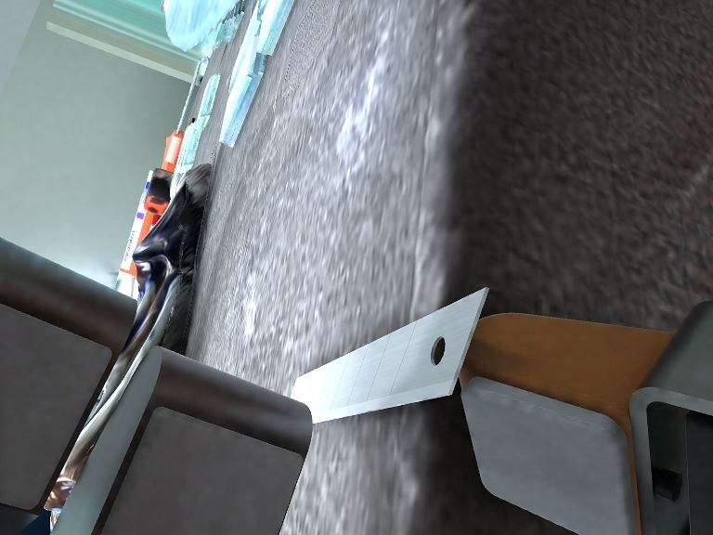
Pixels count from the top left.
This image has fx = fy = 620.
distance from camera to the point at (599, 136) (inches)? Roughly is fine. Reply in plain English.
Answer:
I'd say 6 in.
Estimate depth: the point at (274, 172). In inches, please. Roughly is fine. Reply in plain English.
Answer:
Maybe 12 in.
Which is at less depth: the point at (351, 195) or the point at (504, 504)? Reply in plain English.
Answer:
It looks like the point at (504, 504) is nearer.
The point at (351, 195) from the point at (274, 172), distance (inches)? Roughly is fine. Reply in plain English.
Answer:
roughly 5 in
